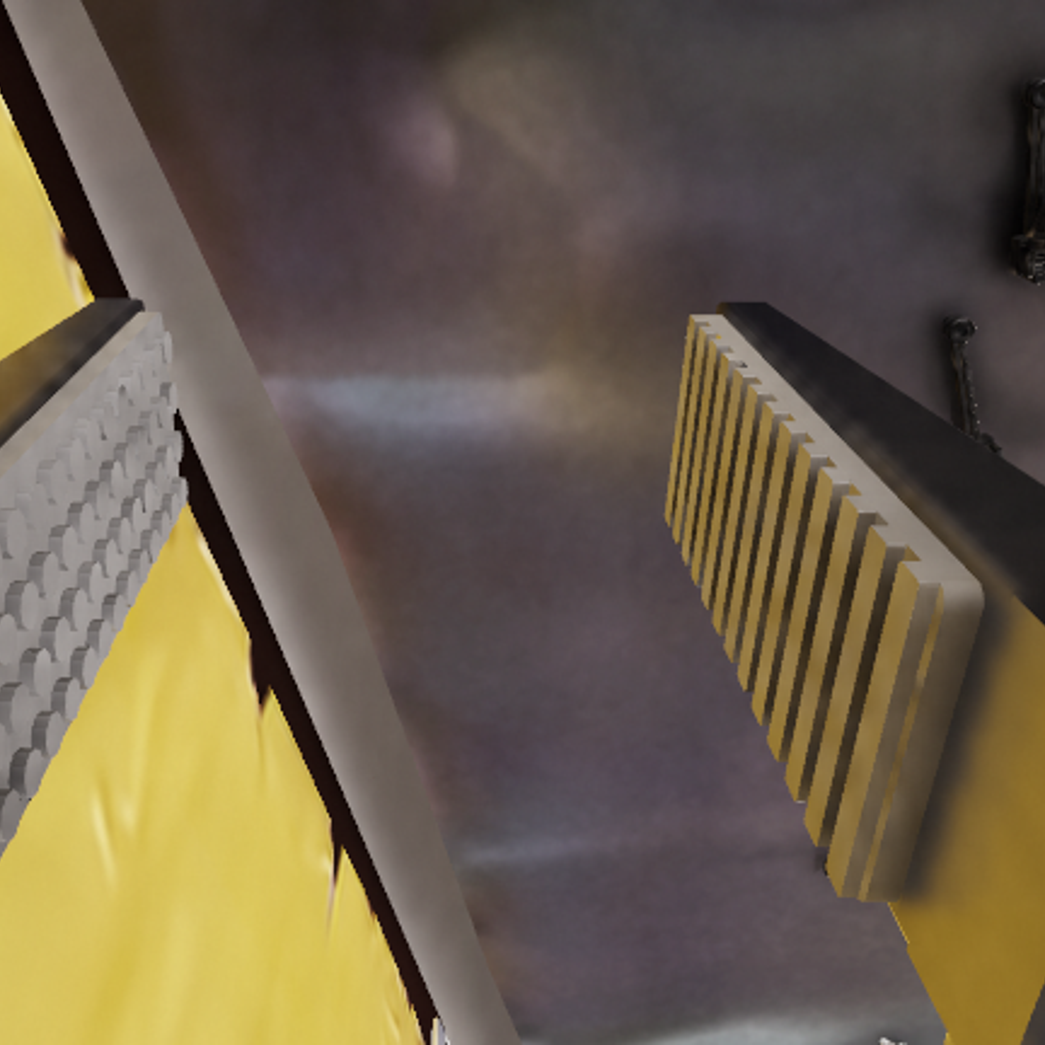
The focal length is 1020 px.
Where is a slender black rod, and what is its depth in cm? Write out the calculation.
Pixel: (1019, 264)
Endpoints: (1037, 77), (1037, 283)
Span in pixels = 283 − 77 = 206 px
True span ≈ 5.1 cm
Depth = focal length × true span / span in pixels = 1020 × 5.1 / 206 = 25.3 cm
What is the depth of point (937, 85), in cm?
25.5
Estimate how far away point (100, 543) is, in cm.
8.2
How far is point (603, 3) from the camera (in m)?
0.250
